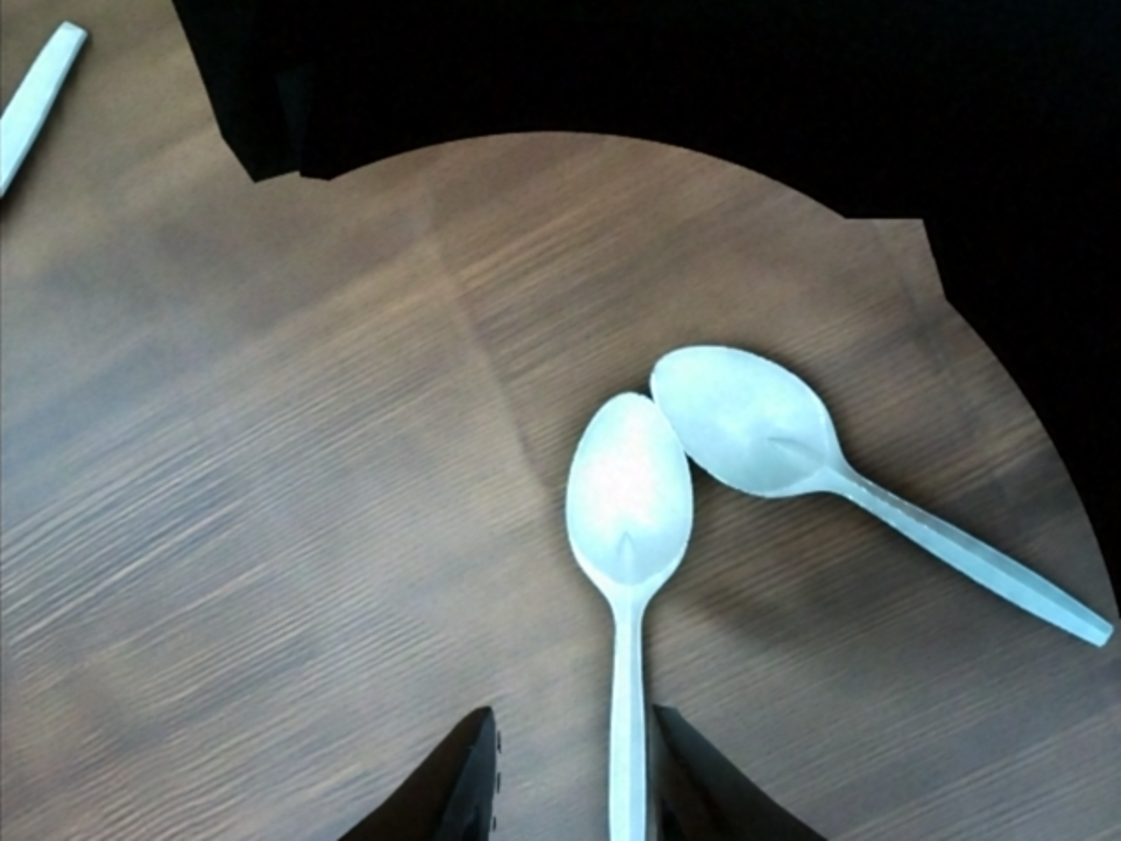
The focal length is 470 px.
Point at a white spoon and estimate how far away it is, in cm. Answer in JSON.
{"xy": [787, 452], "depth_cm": 14.4}
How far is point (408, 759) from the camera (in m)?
0.155
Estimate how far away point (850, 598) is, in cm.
15.2
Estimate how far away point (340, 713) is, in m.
0.155
